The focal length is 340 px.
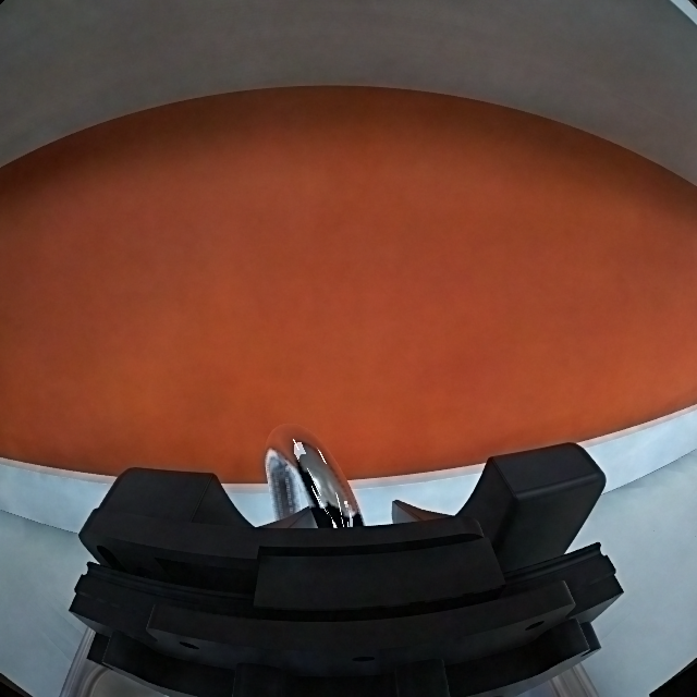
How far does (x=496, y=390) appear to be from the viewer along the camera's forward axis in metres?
0.32

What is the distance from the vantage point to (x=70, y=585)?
0.23 m

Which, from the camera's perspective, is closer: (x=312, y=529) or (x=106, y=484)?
(x=312, y=529)

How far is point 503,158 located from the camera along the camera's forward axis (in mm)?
252

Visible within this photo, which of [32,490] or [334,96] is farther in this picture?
[32,490]

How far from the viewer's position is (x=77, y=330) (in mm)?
258

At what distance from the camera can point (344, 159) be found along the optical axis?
24.4 centimetres

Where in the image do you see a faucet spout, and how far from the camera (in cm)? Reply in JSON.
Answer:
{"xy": [284, 452], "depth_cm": 14.8}

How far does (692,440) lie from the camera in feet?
1.27

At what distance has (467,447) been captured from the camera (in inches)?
13.08

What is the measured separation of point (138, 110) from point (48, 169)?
0.12m

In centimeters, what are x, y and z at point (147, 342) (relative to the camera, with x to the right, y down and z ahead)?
(-18.3, -0.5, 27.0)

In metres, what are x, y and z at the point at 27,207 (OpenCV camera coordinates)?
(-0.332, -0.146, 0.214)

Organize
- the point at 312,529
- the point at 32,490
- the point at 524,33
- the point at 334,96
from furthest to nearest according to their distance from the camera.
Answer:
the point at 32,490, the point at 334,96, the point at 524,33, the point at 312,529

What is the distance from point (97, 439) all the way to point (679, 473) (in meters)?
0.87

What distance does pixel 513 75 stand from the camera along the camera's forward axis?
0.18m

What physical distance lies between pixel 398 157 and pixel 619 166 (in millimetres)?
273

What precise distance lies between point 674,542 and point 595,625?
194mm
